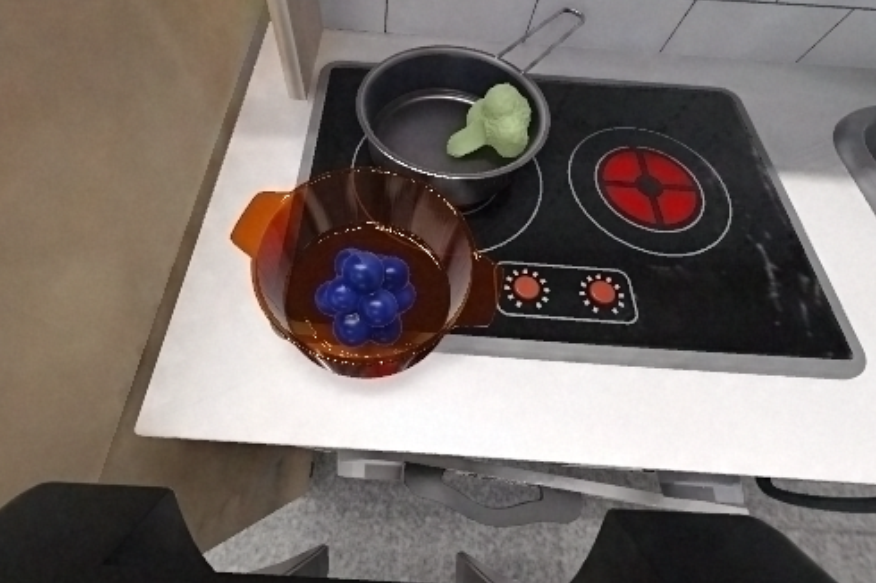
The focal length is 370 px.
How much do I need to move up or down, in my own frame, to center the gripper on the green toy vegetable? Shift 17.3 cm up to line up.
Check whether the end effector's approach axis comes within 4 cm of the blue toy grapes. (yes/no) No.
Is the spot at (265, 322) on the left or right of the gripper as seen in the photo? I'd say left.
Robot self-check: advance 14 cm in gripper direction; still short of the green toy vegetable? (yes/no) No.
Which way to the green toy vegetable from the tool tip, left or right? The answer is right.
